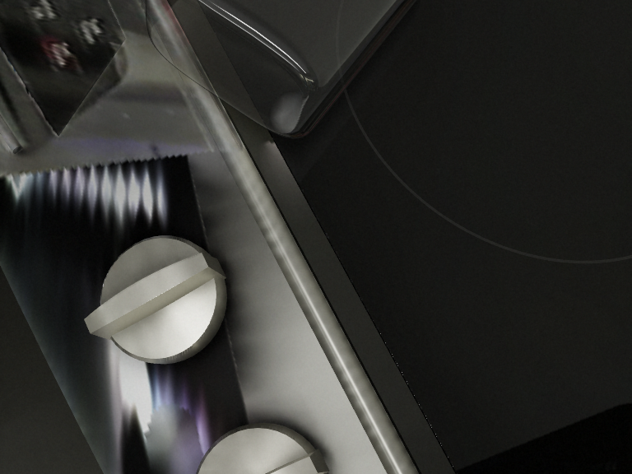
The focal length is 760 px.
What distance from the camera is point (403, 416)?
28.3 cm

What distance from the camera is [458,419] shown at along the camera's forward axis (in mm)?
287

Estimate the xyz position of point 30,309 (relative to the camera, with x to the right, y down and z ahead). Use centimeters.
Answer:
(-12.0, 3.1, 31.9)

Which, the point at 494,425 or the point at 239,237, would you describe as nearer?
the point at 494,425

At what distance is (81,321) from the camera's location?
31.4 cm

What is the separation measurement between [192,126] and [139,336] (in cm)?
9.2

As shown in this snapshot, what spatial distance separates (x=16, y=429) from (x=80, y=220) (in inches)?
35.73

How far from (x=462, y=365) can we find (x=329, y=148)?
10.5 cm

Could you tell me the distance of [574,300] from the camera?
0.315m

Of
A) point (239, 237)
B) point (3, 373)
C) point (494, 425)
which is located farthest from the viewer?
point (3, 373)

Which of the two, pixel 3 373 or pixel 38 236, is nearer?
pixel 38 236

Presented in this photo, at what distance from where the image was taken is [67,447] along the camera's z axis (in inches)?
44.00

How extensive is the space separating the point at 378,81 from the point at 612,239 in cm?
12.4

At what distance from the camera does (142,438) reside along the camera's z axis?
0.982 ft

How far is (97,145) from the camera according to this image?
0.330 meters

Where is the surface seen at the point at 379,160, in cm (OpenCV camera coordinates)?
(2.7, -3.3, 32.5)

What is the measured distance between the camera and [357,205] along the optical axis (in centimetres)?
31.4

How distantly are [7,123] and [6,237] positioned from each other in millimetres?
53

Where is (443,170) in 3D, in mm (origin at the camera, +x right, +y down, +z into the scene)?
(55, -29, 328)

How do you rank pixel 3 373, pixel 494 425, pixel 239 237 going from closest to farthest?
pixel 494 425, pixel 239 237, pixel 3 373

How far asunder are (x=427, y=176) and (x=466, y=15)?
0.093 metres

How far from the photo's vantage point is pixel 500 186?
1.084 feet
